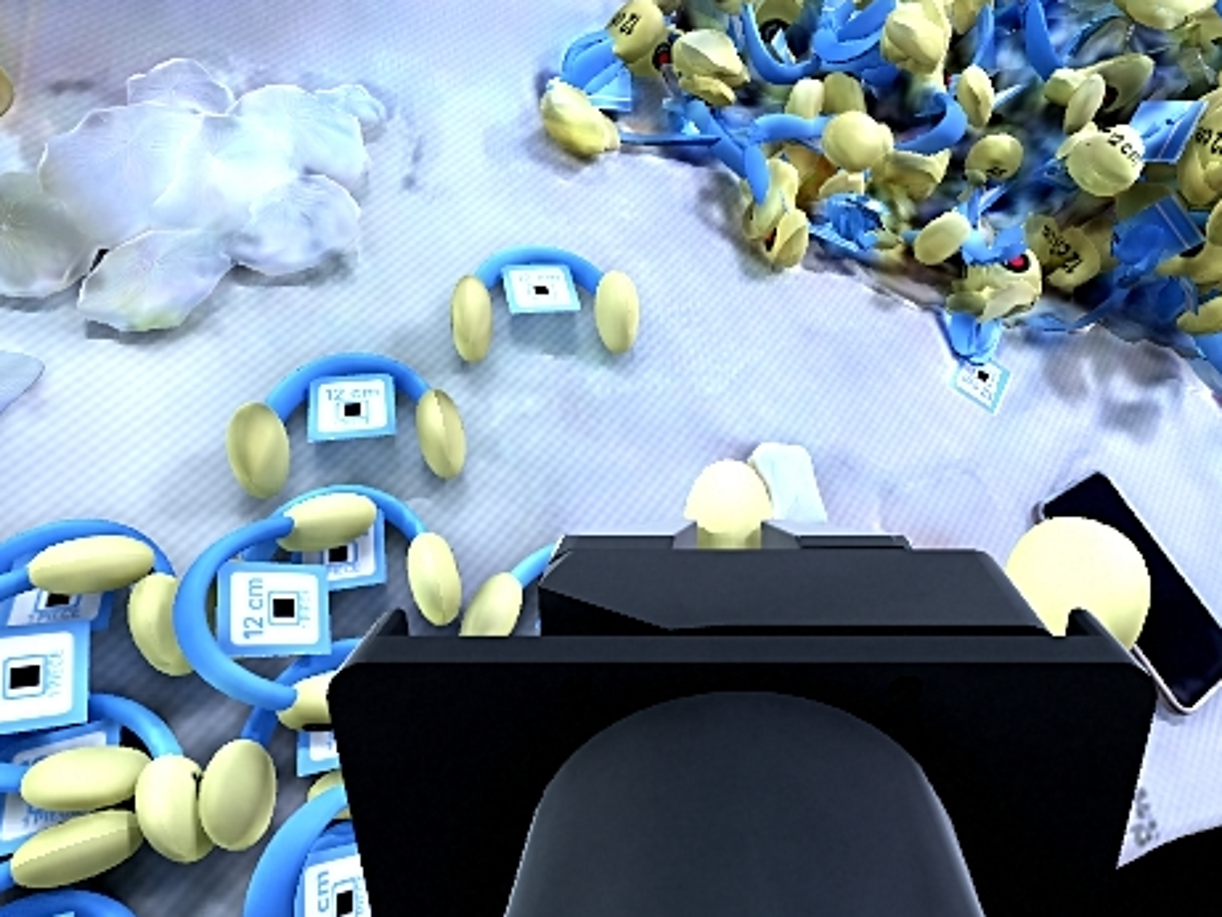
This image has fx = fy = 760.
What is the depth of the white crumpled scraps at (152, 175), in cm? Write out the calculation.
Real size: about 12.2 cm
Edge pixels: (124, 106), (204, 299)
Apparent size = sqrt((204 - 124)^2 + (299 - 106)^2) = 209 px
Depth = focal length * real size / apparent size = 760 * 12.2 / 209 = 44.4 cm
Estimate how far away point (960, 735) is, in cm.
9.5
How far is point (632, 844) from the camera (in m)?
0.074
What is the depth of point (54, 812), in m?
0.302
